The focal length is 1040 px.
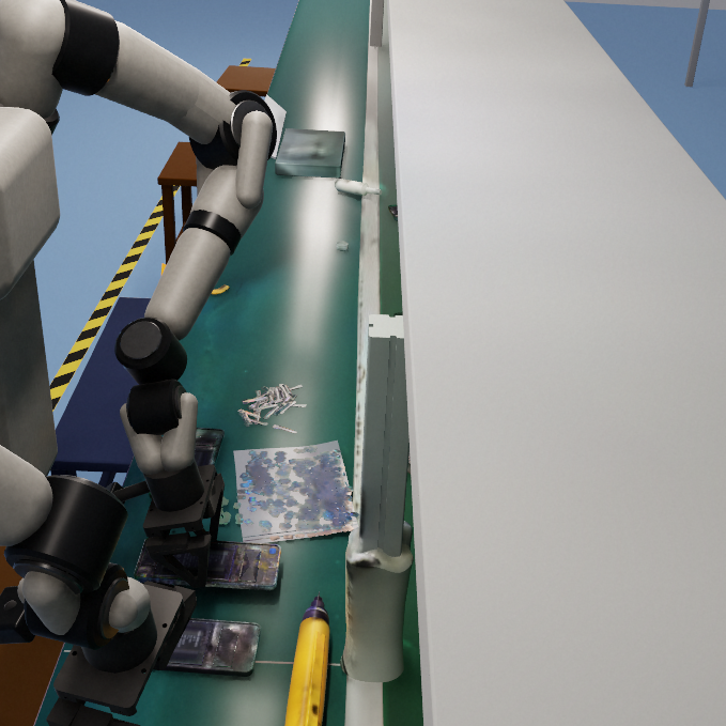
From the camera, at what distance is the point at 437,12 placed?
1.887m

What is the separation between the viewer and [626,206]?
1082 mm

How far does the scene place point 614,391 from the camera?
0.759 m

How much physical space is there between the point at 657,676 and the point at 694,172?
0.795m

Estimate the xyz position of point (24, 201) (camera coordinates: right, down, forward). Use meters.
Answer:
(-0.305, -0.146, 0.934)

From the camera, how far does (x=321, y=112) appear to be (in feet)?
9.234

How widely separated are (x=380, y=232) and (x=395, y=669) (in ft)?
3.867

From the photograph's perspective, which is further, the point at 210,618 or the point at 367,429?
the point at 210,618

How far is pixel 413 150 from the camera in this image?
121.0cm

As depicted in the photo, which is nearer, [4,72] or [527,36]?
[4,72]

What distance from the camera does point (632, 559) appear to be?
59.8 cm

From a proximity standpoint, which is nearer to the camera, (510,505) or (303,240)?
(510,505)

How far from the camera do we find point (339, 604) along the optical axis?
1184 mm

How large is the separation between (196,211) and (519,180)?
14.31 inches

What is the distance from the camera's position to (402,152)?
1202mm

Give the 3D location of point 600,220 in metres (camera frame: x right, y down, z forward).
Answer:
(0.239, -0.143, 1.046)

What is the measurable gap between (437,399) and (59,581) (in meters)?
0.282

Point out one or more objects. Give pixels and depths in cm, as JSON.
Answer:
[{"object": "blotchy square sheet", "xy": [273, 506], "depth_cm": 132.8}, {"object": "rectangular container", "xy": [314, 154], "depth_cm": 242.5}, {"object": "upright post", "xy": [384, 491], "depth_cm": 98.8}]
